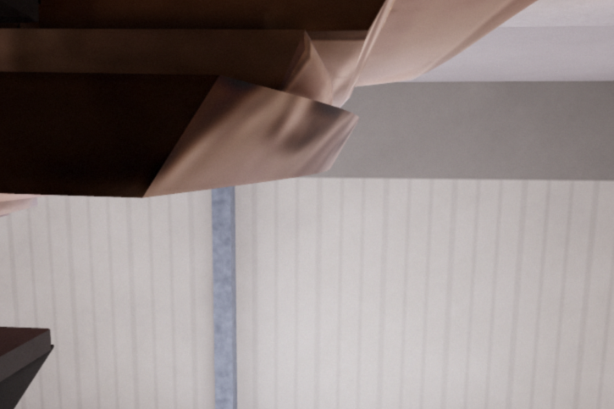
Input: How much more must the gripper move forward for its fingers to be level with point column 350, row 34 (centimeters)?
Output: 2.5
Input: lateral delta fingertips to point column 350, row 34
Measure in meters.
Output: right: 0.097
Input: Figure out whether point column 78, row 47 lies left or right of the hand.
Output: right
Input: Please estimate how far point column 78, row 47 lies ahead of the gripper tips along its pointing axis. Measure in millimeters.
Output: 15
